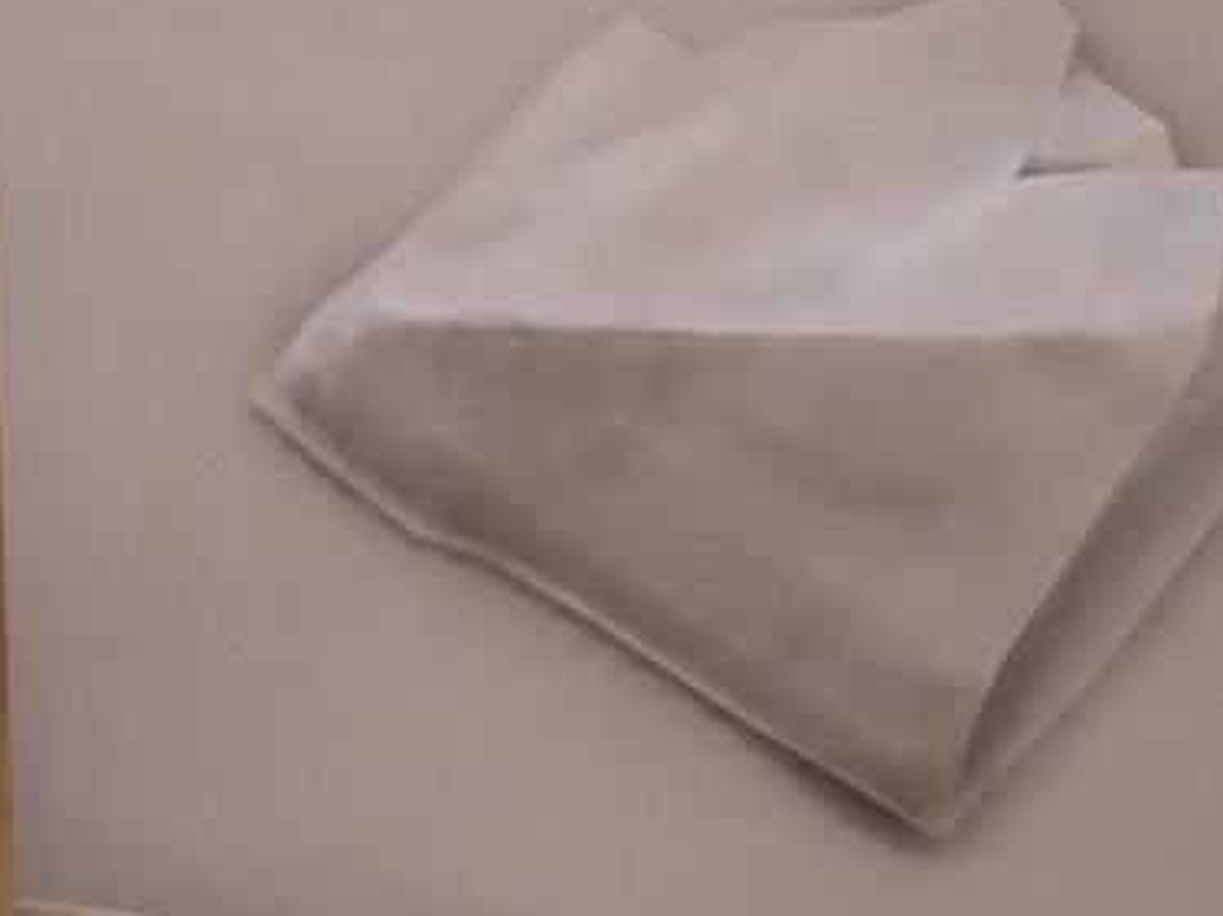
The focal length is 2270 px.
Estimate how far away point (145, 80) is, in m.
0.366
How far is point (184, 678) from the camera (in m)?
0.311
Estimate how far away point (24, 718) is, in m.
0.308
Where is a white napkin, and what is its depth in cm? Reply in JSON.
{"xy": [629, 315], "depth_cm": 31.0}
